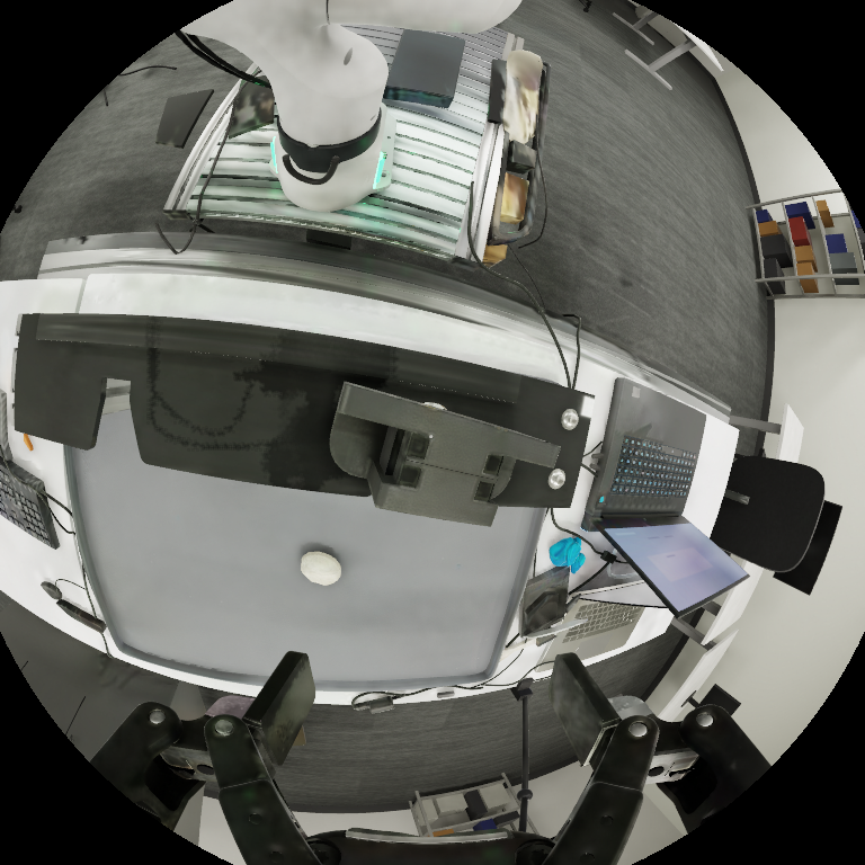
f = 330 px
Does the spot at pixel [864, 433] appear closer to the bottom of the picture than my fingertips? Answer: no
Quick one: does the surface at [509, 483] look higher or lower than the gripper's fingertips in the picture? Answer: higher
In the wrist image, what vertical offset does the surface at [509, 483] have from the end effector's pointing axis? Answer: 55mm up
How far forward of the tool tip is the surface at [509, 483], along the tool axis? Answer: 91mm
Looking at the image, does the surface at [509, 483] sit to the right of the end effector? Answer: yes
